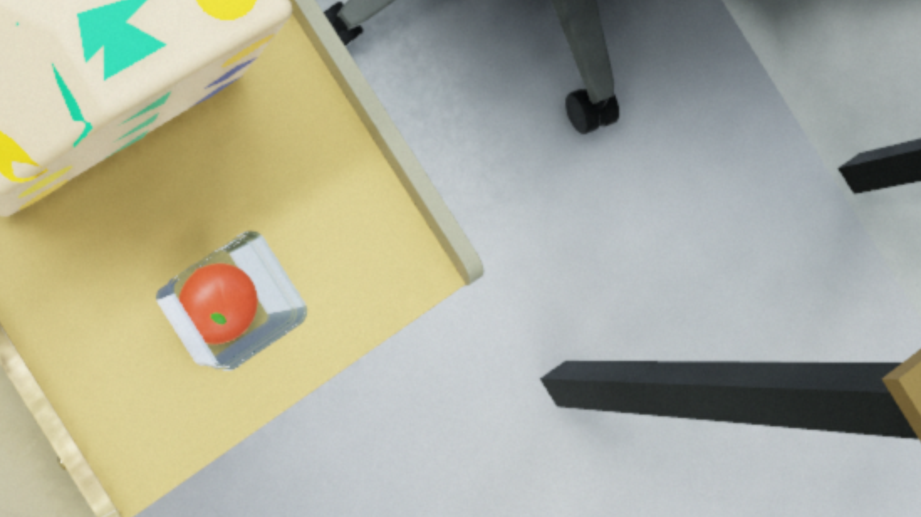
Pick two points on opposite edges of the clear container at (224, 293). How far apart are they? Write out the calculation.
True span ≈ 6.0 cm
Edges: (202, 258), (262, 350)
Span in the image = √((262 − 202)² + (350 − 258)²) = 110 px
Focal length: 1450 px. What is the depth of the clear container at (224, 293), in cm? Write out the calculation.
Depth = focal length × true span / span in the image = 1450 × 6.0 / 110 = 79.1 cm
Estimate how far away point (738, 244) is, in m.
2.095
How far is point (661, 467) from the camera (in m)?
2.005
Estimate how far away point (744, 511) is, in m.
2.021
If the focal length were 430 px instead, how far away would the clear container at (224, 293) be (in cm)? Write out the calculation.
Depth = focal length × true span / span in the image = 430 × 6.0 / 110 = 23.5 cm
